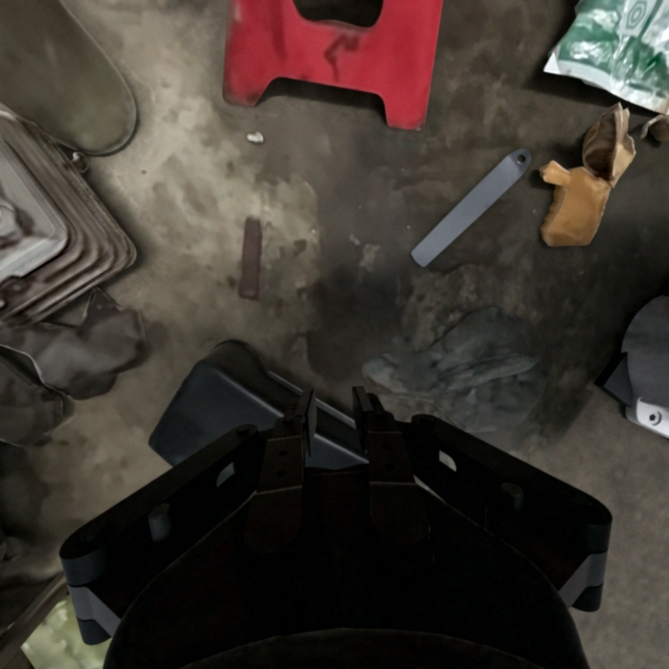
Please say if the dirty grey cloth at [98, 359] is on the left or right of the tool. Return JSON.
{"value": "left"}
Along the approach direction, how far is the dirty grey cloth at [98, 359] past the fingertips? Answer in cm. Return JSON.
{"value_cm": 9.5}
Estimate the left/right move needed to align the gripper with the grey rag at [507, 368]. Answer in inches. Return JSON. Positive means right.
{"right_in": 7.1}
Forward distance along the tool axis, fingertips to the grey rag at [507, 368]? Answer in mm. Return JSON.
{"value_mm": 100}
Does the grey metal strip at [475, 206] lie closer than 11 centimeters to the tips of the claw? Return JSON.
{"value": false}
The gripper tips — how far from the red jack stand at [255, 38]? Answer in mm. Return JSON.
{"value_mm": 294}
